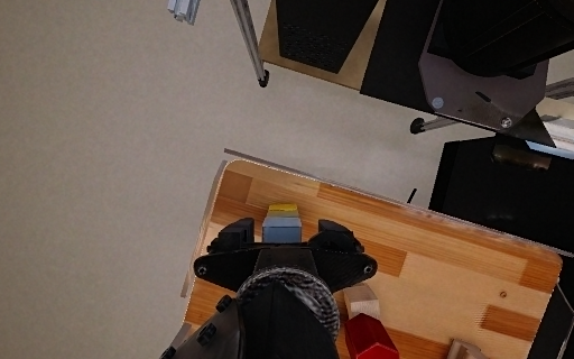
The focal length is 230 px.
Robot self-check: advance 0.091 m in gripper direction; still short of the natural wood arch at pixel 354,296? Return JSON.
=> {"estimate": false}
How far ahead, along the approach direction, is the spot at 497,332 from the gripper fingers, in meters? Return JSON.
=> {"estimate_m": 0.067}
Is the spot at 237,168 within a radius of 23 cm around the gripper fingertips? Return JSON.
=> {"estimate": true}
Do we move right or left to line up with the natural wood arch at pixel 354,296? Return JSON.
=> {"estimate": "right"}
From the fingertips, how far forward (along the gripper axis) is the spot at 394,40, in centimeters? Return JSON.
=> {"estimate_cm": 2.0}
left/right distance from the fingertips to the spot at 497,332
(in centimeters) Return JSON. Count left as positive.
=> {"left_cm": -24.4}
